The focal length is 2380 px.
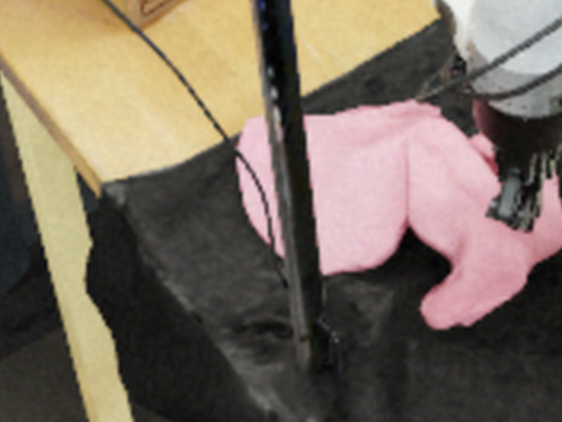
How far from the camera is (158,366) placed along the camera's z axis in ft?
6.61

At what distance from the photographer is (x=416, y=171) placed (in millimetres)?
1846

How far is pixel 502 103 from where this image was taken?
1606 millimetres

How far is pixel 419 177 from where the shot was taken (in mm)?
1842

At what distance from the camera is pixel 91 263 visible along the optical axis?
204.7cm

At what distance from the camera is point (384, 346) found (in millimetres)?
1836

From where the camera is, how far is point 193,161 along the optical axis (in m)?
1.97

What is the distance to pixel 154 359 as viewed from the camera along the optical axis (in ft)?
6.63
